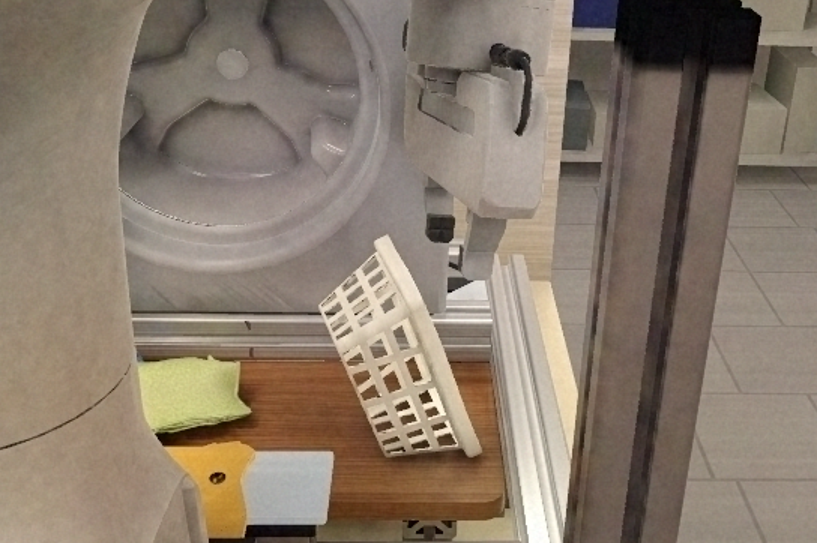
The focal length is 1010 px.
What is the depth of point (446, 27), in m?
0.581
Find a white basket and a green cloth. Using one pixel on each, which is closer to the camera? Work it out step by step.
White basket: at (413, 321), depth: about 65.6 cm
Green cloth: at (194, 386), depth: about 73.3 cm
Comparison: 65.6 < 73.3
Closer to the camera: white basket
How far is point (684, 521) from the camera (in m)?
1.940
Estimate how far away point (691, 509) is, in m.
1.973
